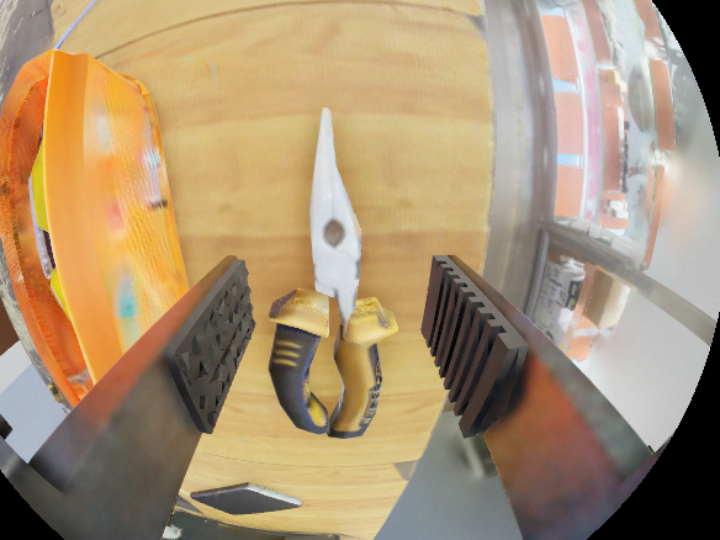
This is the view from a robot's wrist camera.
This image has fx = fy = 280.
* **the black phone near (261, 498) approach depth from the gripper tips (mm):** 34
* **fingertip approach distance the surface at (115, 273) (mm):** 7
* **fingertip offset to the surface at (32, 130) (mm; positive means right and up and forward):** (-162, +67, +24)
